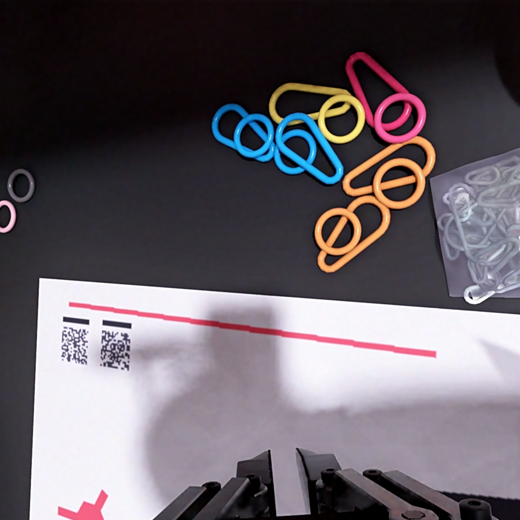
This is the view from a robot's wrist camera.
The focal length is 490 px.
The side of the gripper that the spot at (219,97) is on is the left.
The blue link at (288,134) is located 16 centimetres from the end effector's fingertips.
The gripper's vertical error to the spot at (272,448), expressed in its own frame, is 1 centimetre down.
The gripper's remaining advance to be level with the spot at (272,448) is 5 centimetres.
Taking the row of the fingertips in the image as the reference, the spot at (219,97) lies above it.
